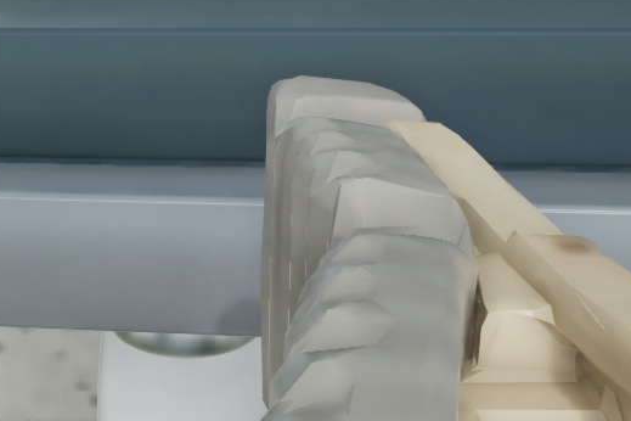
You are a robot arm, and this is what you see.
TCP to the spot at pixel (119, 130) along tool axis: 5cm
